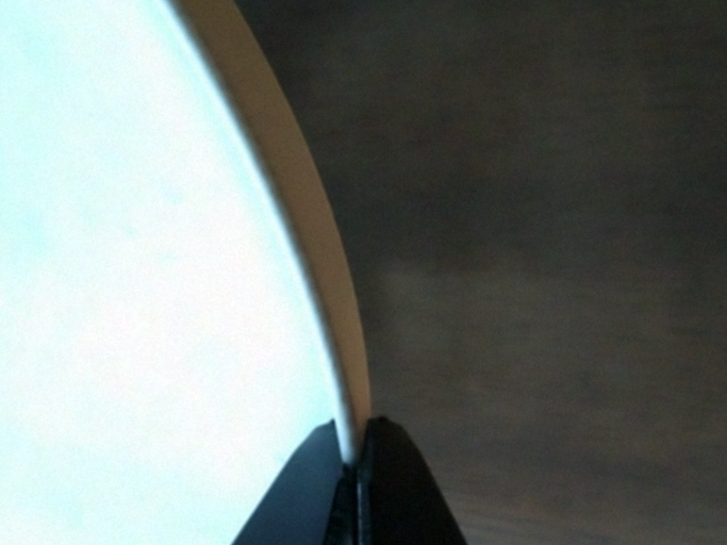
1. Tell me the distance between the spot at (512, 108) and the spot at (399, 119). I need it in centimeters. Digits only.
2.5
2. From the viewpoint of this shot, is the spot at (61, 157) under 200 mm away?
Yes
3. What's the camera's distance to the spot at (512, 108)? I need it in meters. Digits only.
0.168
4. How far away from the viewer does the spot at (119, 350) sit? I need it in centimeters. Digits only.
12.2
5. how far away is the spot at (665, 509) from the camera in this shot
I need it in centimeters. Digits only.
18.0
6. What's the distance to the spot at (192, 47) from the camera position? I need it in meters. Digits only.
0.066
